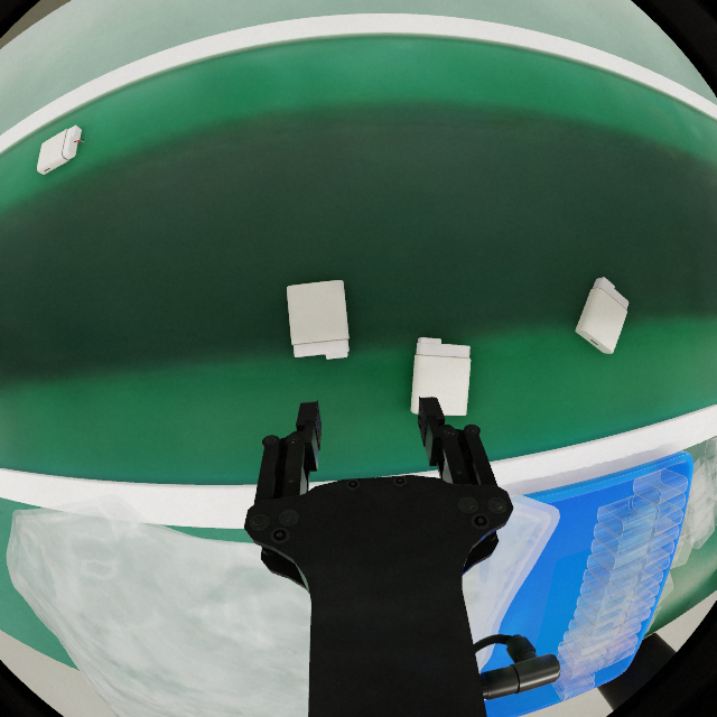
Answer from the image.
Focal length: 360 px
How far back from the lens is pixel <378, 622>? 7.6 cm.
Pixel <301, 422> vs the clear case near <595, 603>, which is nearer the lens? Pixel <301, 422>.
is the white component near <317, 299> behind pixel <441, 597> depth-wise
Answer yes or no. Yes.
What's the depth to pixel <453, 391>? 24.4 cm.
Can you tell how far pixel <459, 376> is from the camera? 24.4 cm.
What's the camera depth reading for pixel <312, 296>? 24.1 cm.
